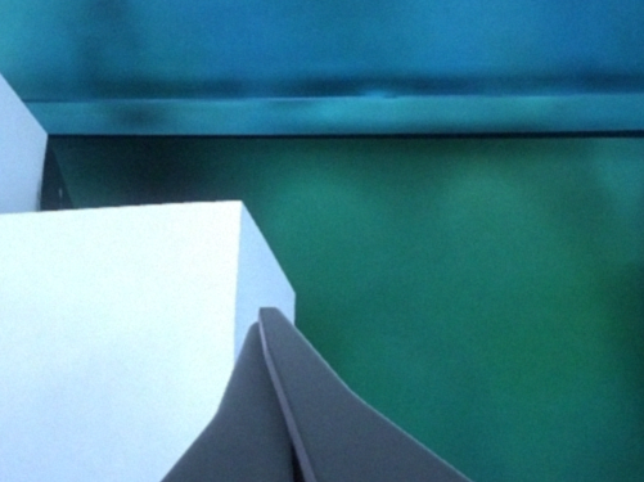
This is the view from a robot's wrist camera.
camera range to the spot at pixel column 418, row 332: 508 mm
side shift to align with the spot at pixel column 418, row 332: right: 132 mm
